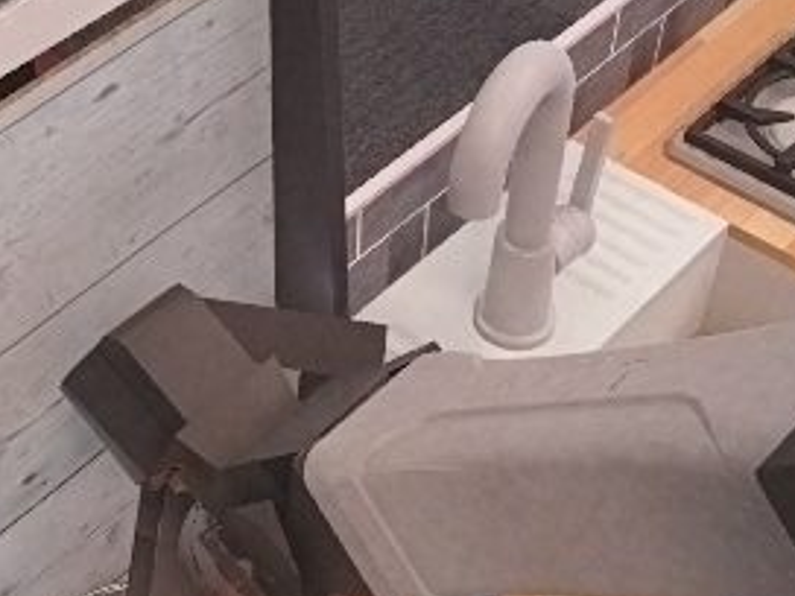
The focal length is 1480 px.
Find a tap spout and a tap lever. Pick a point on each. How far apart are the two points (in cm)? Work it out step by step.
Tap spout: pixel (492, 130), depth ≈ 70.0 cm
Tap lever: pixel (583, 220), depth ≈ 86.7 cm
Gap in the image plane ≈ 9.8 cm
Depth gap = 86.7 − 70.0 = 16.7 cm
Straight-line distance = √(gap in the image plane² + depth gap²) = √(9.8² + 16.7²) = 19.4 cm
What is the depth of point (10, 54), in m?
0.516
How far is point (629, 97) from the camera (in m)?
1.029
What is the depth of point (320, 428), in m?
0.461
